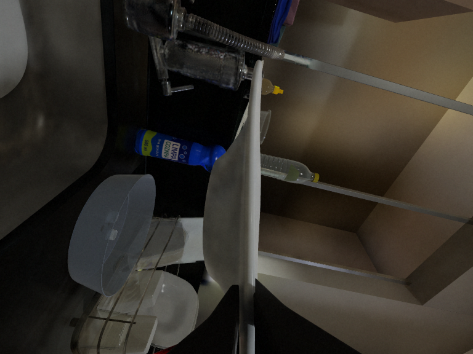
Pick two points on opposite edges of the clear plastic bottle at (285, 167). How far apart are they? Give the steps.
Real size ≈ 7.0 cm
Endpoints: (283, 180), (288, 159)
Apparent size = √((288 − 283)² + (180 − 159)²) = 22 px
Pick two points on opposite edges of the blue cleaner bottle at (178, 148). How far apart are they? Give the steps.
Real size ≈ 6.1 cm
Endpoints: (176, 161), (181, 139)
Apparent size = √((181 − 176)² + (161 − 139)²) = 23 px
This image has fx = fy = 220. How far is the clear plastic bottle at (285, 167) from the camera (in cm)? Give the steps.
Distance from the camera = focal length × real size / apparent size = 220 × 7.0 / 22 = 70.0 cm
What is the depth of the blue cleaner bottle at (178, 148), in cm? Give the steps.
Distance from the camera = focal length × real size / apparent size = 220 × 6.1 / 23 = 58.3 cm
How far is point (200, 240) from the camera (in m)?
0.816
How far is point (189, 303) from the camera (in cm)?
80.1
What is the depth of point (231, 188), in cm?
13.0
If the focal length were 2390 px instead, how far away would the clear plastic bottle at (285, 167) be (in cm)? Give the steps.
Distance from the camera = focal length × real size / apparent size = 2390 × 7.0 / 22 = 760.5 cm
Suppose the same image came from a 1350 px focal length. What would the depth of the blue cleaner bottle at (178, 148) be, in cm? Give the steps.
Distance from the camera = focal length × real size / apparent size = 1350 × 6.1 / 23 = 358.0 cm
